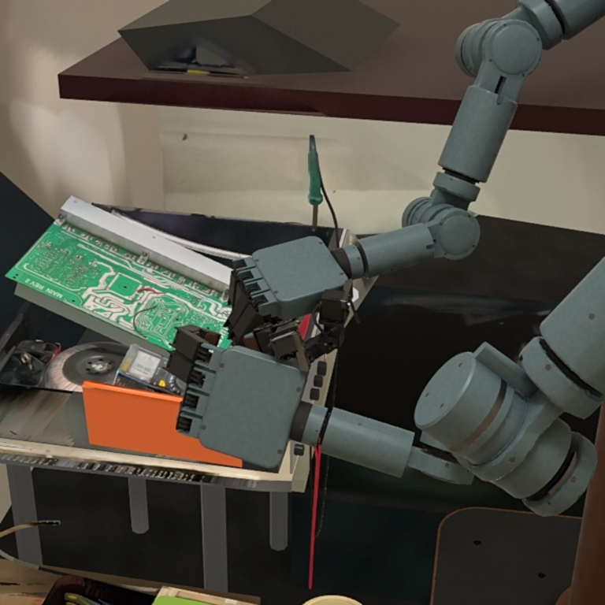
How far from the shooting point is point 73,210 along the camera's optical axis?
5.341 feet

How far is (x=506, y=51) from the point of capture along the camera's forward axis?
4.802 ft

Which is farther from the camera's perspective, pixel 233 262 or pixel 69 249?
pixel 69 249

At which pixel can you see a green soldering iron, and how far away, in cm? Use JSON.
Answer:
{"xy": [314, 182], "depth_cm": 174.6}

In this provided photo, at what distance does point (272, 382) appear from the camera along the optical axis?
3.962 ft

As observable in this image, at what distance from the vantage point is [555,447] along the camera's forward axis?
37.09 inches

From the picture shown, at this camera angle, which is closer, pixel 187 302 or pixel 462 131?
pixel 462 131

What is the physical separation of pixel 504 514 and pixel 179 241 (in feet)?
2.13

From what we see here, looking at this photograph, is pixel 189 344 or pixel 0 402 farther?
pixel 0 402

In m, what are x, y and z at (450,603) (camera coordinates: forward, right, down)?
(1.664, 0.207, 0.420)

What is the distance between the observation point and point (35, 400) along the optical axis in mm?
1432

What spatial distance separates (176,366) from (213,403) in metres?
0.06

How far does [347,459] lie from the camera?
3.964 feet

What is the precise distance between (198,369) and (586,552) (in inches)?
24.29

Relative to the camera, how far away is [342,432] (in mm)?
1196

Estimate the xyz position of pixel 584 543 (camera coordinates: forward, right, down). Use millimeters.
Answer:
(1528, 363, 309)

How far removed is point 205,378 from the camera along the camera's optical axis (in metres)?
1.22

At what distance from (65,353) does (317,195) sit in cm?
45.5
